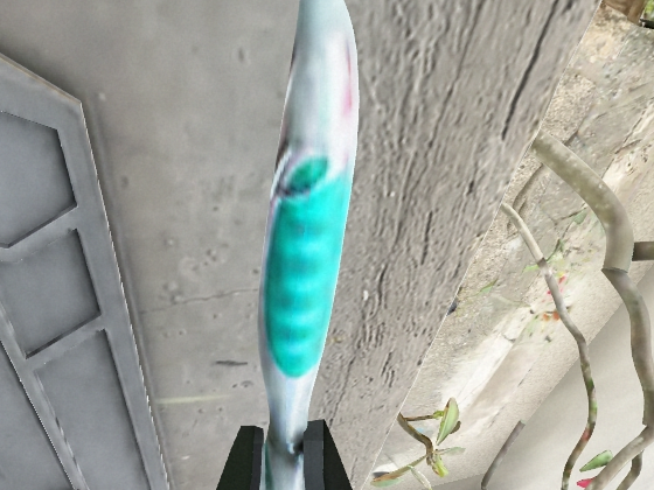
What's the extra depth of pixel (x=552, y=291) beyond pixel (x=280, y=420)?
Approximately 57.3 centimetres
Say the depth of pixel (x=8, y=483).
Approximately 21.2 centimetres
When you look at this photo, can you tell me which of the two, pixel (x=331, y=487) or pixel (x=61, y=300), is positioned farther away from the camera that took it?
Pixel (x=61, y=300)
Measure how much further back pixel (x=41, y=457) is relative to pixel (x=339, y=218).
Approximately 14.6 centimetres
